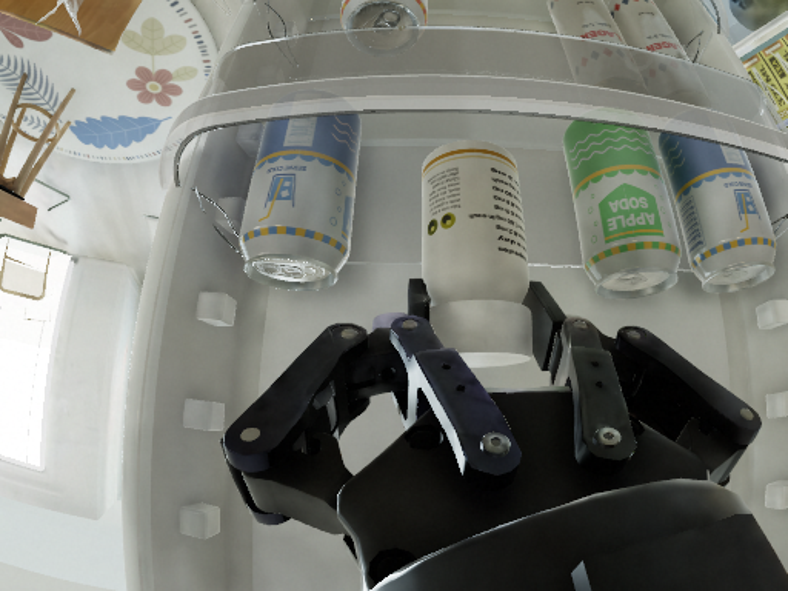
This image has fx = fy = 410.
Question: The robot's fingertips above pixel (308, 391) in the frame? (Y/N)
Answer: Y

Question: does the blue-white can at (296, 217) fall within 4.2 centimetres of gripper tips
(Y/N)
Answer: N

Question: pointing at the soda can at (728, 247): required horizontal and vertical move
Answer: right by 16.3 centimetres, up by 2.3 centimetres

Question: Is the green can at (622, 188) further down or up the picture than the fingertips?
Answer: up

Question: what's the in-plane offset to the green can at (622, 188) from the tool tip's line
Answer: right by 9.9 centimetres, up by 4.4 centimetres

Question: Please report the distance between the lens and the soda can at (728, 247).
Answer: roughly 18.1 centimetres

